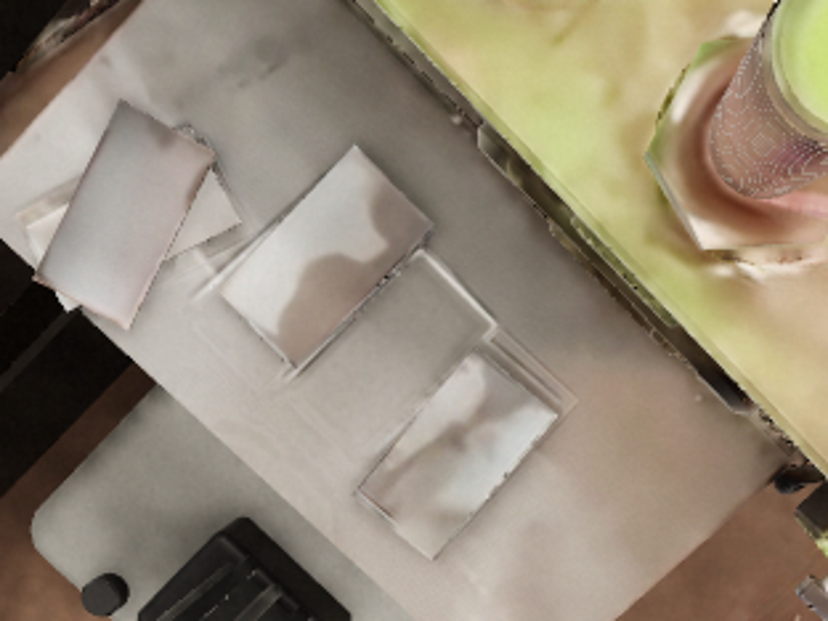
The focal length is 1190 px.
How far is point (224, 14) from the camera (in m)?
0.664
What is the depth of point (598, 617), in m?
0.715
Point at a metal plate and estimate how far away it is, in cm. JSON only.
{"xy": [508, 415], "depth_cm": 68.7}
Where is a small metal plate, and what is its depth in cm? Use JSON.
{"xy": [110, 279], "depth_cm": 67.9}
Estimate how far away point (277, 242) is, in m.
0.676
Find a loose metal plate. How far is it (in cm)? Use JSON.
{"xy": [362, 224], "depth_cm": 67.5}
